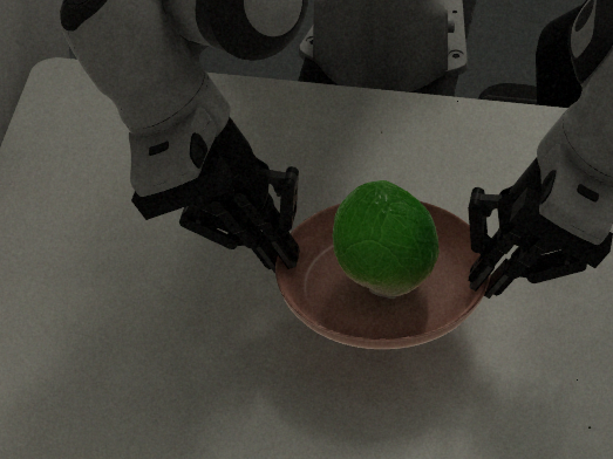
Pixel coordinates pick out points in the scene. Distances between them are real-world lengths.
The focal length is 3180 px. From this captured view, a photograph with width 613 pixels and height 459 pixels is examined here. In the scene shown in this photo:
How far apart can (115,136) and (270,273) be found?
0.877 feet

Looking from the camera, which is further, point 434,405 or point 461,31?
point 461,31

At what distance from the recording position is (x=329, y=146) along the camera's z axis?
3.24 metres

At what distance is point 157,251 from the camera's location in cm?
312.2

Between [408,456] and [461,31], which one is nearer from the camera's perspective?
[408,456]

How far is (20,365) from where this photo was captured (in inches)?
118.22

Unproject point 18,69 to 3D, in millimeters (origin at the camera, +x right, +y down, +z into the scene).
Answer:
(-301, -167, 3328)

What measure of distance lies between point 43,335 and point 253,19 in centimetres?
43.3

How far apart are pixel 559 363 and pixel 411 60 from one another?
55.9 cm

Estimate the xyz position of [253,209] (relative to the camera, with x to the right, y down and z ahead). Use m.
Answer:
(-0.049, -0.019, 2.940)

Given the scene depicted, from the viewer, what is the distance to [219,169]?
284.8 centimetres

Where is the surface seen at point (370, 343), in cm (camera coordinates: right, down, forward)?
(5.9, 10.5, 290.7)

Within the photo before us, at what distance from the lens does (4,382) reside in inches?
117.58

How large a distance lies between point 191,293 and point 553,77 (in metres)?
0.57

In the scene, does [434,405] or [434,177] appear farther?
[434,177]

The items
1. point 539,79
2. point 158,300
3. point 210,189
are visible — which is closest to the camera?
point 210,189

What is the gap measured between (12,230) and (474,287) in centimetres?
48.9

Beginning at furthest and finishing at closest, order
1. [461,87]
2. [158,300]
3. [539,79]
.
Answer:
[461,87], [539,79], [158,300]

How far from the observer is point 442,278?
3000 millimetres

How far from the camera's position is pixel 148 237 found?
3138 millimetres

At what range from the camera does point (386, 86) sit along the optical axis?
11.299ft

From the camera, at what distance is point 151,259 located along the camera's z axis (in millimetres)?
3113

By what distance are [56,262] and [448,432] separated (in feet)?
1.47
